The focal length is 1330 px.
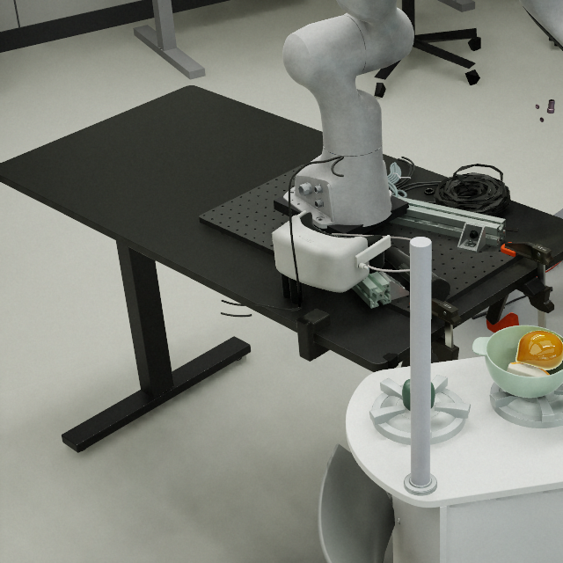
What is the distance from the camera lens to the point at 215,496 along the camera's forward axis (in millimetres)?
3130

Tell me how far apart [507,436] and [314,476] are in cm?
140.4

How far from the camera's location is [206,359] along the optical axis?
139.96 inches

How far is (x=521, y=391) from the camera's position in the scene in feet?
5.93

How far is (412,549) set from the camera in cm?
194.7

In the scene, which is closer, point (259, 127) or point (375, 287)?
point (375, 287)

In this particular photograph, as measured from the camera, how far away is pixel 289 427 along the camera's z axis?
131.57 inches

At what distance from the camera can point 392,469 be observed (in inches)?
69.23

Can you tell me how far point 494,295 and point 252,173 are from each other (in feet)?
2.35

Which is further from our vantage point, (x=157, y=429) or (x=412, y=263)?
(x=157, y=429)

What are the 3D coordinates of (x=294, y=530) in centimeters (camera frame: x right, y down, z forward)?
(2.9, 56.0, 300.7)

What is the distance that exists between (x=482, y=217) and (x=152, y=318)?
1.09 metres

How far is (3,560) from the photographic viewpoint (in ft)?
9.82

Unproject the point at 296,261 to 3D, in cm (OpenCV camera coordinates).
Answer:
(2.7, -3.5, 233.2)

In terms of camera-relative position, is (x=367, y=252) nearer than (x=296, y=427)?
Yes

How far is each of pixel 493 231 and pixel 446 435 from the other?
765 mm

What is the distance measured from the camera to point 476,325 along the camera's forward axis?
12.068 feet
